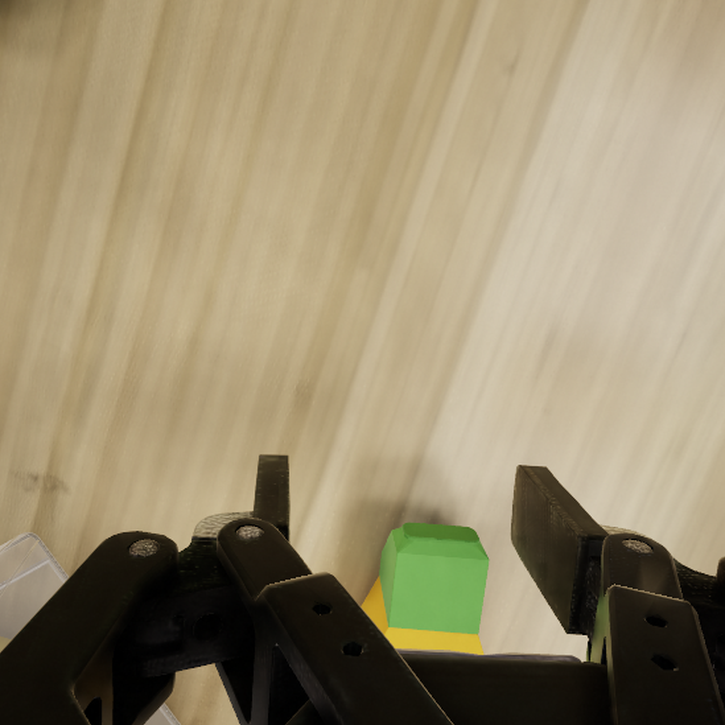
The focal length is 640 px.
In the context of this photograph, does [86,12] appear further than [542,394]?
No

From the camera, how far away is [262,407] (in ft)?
0.795

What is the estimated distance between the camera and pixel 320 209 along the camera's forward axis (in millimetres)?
225

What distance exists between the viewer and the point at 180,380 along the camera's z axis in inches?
9.34

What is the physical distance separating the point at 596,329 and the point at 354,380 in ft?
0.301

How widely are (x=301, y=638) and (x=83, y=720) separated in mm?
27

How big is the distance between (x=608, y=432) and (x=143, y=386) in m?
0.178

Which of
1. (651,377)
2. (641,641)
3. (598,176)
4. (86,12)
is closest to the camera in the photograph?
(641,641)

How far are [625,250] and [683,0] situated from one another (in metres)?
0.085

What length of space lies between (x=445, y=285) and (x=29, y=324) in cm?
15.5

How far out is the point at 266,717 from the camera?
0.096 meters

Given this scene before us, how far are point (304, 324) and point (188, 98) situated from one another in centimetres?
9.0

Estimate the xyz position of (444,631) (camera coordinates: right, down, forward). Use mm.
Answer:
(28, 94, 234)

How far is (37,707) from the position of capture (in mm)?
76

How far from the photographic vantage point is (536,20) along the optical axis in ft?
0.704

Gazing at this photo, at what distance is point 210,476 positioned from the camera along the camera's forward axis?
9.76 inches

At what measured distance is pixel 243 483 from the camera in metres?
0.250

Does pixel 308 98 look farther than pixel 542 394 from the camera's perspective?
No

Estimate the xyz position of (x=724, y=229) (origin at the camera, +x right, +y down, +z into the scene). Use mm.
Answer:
(130, -49, 238)

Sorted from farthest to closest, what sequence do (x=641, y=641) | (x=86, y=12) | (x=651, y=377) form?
(x=651, y=377), (x=86, y=12), (x=641, y=641)

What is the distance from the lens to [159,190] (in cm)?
21.9

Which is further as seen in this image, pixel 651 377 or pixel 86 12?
pixel 651 377

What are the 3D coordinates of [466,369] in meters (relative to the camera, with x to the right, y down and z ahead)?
(0.039, 0.002, 0.244)
